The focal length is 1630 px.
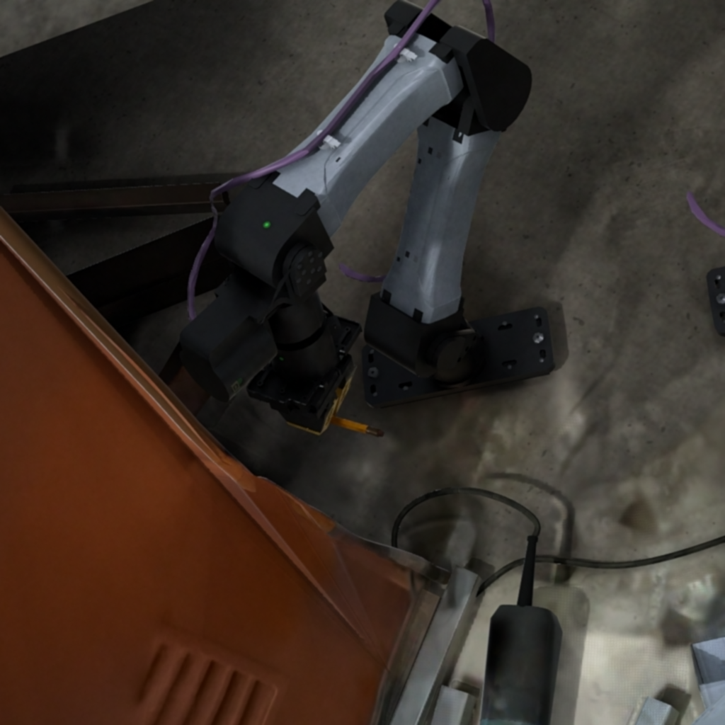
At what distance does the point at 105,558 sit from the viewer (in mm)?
1250

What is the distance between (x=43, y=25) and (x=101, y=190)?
322 millimetres

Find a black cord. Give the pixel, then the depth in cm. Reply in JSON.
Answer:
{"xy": [633, 565], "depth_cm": 152.1}

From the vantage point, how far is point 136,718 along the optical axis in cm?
130.2

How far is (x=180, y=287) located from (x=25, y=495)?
62.9 centimetres

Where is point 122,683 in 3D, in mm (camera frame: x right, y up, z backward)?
(-189, -254, -1285)

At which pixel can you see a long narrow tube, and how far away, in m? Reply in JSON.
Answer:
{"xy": [413, 694], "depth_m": 1.530}

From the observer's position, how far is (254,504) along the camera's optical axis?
133.6cm

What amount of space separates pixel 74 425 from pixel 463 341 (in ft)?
1.518

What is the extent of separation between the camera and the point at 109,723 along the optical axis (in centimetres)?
128.4

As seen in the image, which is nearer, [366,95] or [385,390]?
[366,95]

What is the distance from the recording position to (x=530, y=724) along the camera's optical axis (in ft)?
4.755

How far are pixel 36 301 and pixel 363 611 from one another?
0.491m

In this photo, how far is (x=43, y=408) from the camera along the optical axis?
1.185 metres

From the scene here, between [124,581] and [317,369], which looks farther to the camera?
[317,369]

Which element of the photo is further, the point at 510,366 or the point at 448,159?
the point at 510,366

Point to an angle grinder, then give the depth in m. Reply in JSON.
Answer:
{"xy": [532, 660], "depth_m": 1.465}

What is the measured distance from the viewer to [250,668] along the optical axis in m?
1.386

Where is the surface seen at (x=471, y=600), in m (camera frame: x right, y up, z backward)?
(0.105, -0.227, -1.556)

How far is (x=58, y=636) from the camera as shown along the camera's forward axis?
1.233 meters
